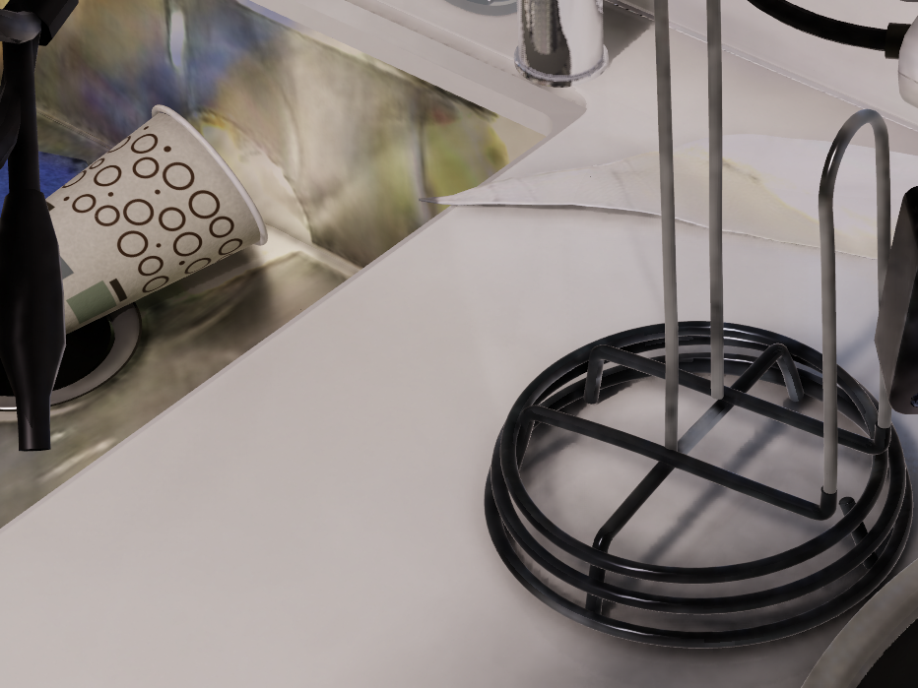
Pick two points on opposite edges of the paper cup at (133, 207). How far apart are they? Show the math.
Physical size ≈ 7.8 cm
Opposite edges: (108, 151), (168, 284)
Apparent size = √((168 − 108)² + (284 − 151)²) = 146 px
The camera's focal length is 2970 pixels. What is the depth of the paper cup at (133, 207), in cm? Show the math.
Depth = focal length × physical size / apparent size = 2970 × 7.8 / 146 = 158.7 cm
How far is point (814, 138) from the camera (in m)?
1.381
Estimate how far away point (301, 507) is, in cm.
118.9
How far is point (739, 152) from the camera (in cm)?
136.7
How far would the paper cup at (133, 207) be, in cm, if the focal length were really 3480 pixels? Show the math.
Depth = focal length × physical size / apparent size = 3480 × 7.8 / 146 = 185.9 cm
